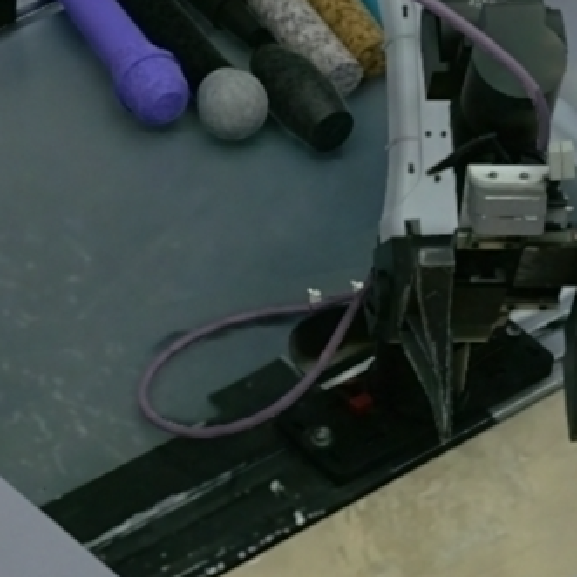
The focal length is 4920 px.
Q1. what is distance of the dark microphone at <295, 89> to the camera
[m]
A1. 3.48

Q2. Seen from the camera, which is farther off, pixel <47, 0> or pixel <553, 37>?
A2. pixel <47, 0>

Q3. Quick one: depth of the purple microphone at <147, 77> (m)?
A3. 3.47

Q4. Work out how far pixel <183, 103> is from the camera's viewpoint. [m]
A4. 3.49

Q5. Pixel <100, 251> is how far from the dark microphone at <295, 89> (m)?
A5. 0.19

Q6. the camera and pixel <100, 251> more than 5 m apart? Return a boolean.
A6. false

